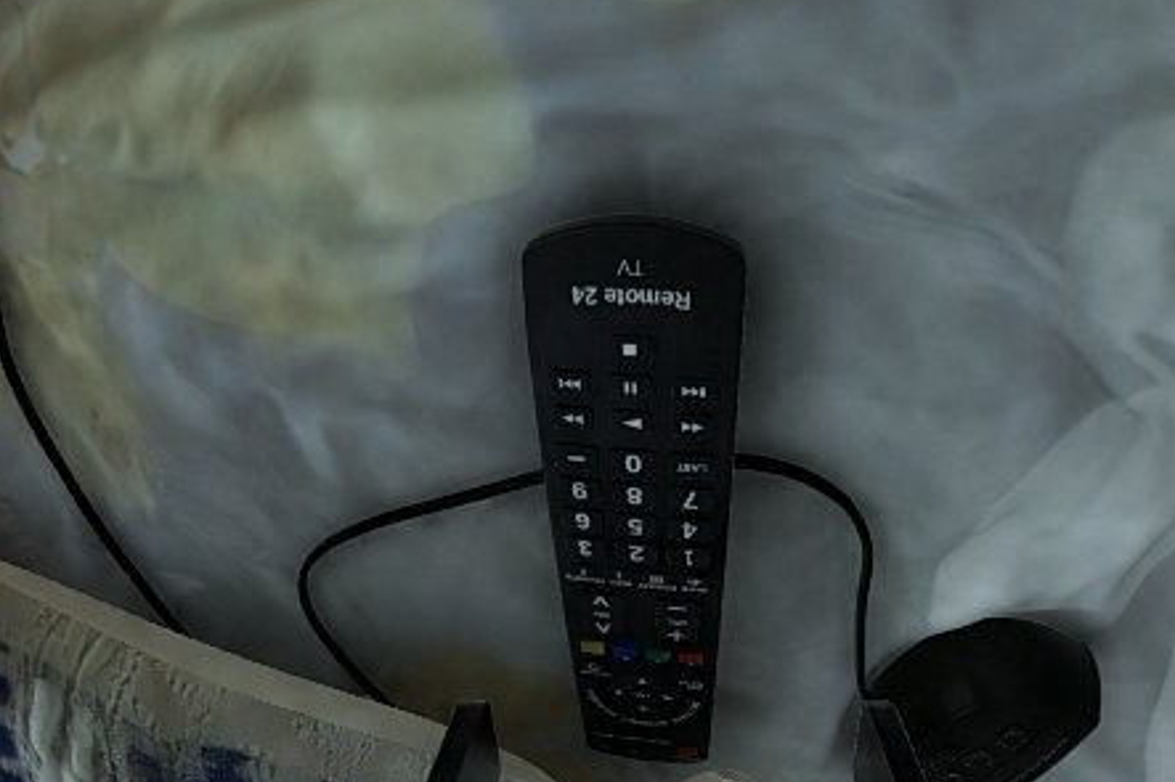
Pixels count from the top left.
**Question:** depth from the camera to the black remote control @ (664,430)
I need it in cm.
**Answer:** approximately 18 centimeters

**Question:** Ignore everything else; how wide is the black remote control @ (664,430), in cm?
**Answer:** approximately 5 centimeters

